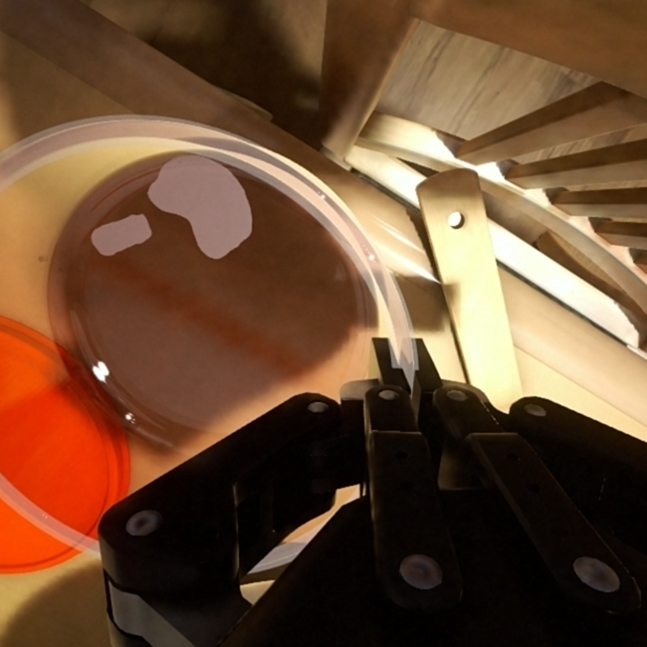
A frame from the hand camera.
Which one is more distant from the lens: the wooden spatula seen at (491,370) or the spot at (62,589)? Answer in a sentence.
Between the spot at (62,589) and the wooden spatula seen at (491,370), the one that lies farther from the camera is the spot at (62,589).
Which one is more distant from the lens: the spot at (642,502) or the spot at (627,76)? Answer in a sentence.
Between the spot at (627,76) and the spot at (642,502), the one that lies farther from the camera is the spot at (627,76).
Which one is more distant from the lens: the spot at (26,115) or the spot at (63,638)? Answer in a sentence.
Between the spot at (63,638) and the spot at (26,115), the one that lies farther from the camera is the spot at (63,638).
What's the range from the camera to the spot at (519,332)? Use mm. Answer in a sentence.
By my estimate, the spot at (519,332) is 238mm from the camera.
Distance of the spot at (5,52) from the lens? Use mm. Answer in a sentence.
The z-distance from the camera to the spot at (5,52) is 211mm.
